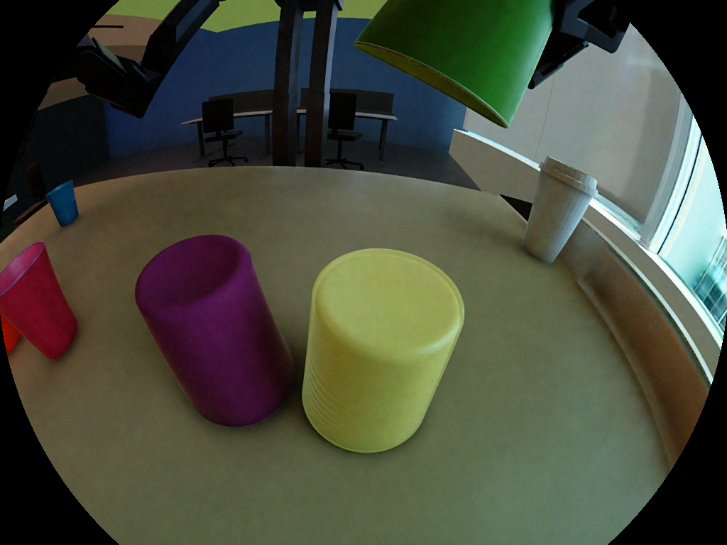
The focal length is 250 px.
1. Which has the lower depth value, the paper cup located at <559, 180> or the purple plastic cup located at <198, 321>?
The purple plastic cup.
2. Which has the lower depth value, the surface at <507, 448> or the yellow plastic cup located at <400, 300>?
The yellow plastic cup located at <400, 300>.
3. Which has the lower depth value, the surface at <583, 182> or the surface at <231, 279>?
The surface at <231, 279>.
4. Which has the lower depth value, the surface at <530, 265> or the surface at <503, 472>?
The surface at <503, 472>.
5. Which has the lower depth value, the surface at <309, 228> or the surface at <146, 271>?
The surface at <146, 271>.
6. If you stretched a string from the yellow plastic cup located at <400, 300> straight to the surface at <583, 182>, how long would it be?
Approximately 301mm.
